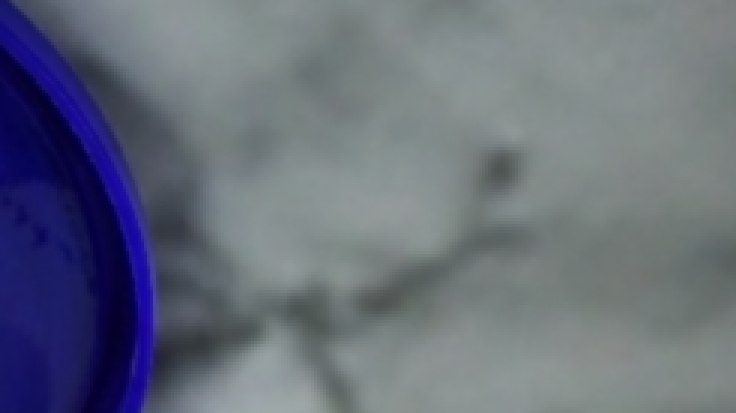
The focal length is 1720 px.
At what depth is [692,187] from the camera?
0.17 m

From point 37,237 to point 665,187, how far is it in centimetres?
5.9

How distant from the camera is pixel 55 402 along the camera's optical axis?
0.17m

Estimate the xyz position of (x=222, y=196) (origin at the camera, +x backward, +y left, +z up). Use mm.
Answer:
(-162, 14, 1)

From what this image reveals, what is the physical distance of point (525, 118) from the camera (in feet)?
0.53

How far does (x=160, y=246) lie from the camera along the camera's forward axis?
16.4 cm

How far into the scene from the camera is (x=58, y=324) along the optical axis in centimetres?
16.4

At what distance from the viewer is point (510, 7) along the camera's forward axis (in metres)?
0.15

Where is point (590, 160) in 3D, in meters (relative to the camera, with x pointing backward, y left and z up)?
(-0.163, -0.021, 0.004)

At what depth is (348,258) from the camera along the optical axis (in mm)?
167

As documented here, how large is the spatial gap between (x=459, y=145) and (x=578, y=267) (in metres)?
0.02

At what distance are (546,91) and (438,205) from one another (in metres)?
0.01

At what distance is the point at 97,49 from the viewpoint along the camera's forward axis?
0.501 ft

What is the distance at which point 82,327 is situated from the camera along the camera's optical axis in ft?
0.54

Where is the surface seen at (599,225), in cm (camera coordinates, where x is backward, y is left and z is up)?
(-16.7, -2.2, -0.2)

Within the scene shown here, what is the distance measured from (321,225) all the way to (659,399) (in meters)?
0.04
